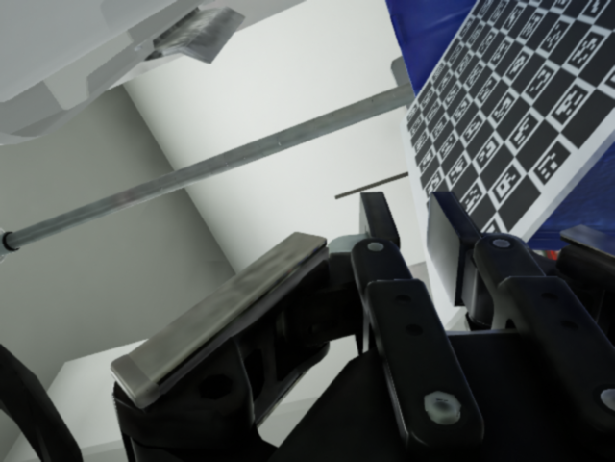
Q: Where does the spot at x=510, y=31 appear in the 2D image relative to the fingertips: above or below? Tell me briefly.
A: The spot at x=510, y=31 appears above the fingertips in the 2D image.
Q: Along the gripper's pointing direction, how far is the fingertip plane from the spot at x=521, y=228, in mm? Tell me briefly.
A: Around 20 millimetres to go.
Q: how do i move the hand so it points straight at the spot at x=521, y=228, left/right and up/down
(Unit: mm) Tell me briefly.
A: Correction is 50 millimetres to the right and 13 millimetres down.
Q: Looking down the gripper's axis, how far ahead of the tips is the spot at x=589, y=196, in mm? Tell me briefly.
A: Still 57 millimetres.
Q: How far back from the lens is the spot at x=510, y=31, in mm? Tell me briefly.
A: Roughly 311 millimetres.
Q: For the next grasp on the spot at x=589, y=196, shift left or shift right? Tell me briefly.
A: From what I can see, right.
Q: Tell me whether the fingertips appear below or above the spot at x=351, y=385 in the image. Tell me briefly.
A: The fingertips appear above the spot at x=351, y=385 in the image.
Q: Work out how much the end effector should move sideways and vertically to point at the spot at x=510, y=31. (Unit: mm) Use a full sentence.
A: The move is 92 millimetres to the right and 45 millimetres up.
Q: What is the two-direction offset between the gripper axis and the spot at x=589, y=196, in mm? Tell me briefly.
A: You'd move 95 millimetres to the right and 15 millimetres down.
